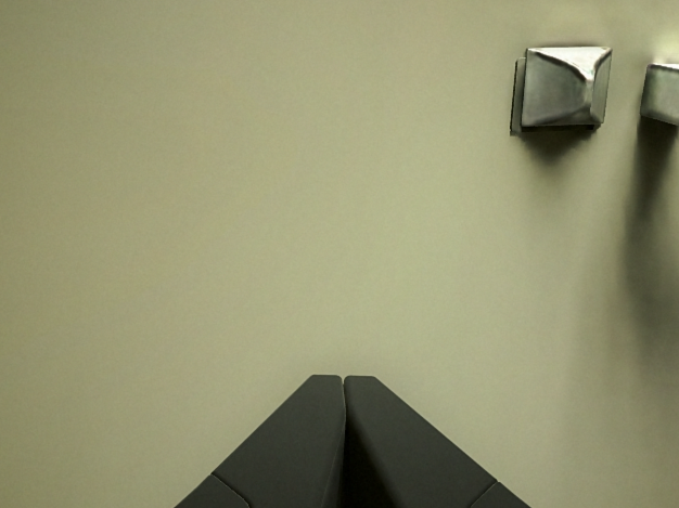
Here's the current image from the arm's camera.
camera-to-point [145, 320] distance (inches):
5.6
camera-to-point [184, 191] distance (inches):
5.4
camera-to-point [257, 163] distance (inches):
5.4
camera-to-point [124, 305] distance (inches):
5.5
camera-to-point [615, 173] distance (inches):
6.0
